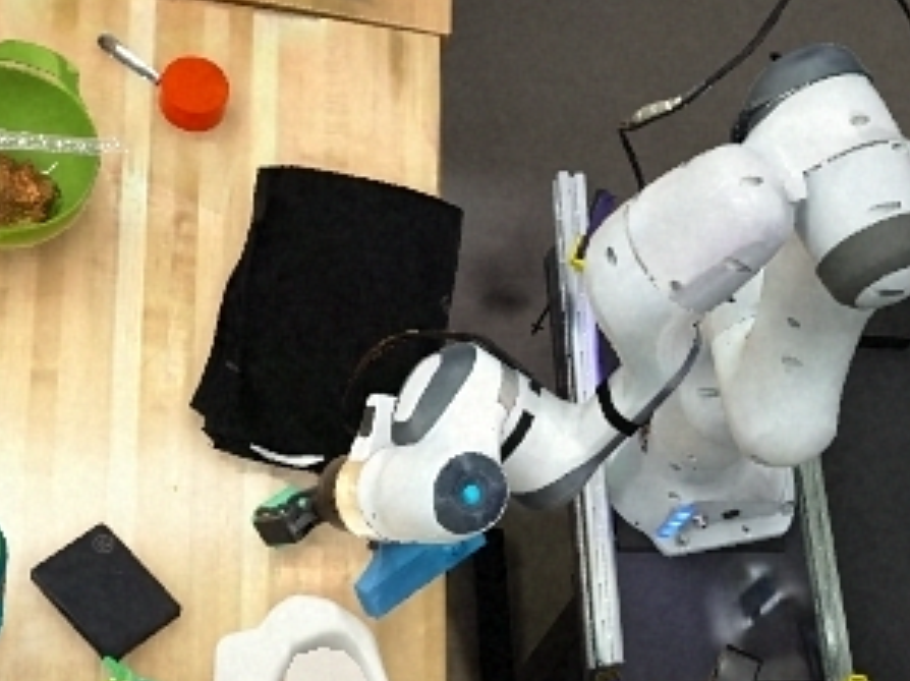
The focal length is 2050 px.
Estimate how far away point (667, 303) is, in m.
1.635
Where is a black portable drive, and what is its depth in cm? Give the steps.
Position in the image: (77, 575)
Edges: (63, 546), (146, 638)
Span in pixels = √((146 − 63)² + (638 − 546)²) = 124 px
Physical span ≈ 12.0 cm
Depth = focal length × physical span / span in pixels = 2050 × 12.0 / 124 = 198.4 cm
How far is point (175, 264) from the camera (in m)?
2.138
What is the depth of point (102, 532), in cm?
200.4
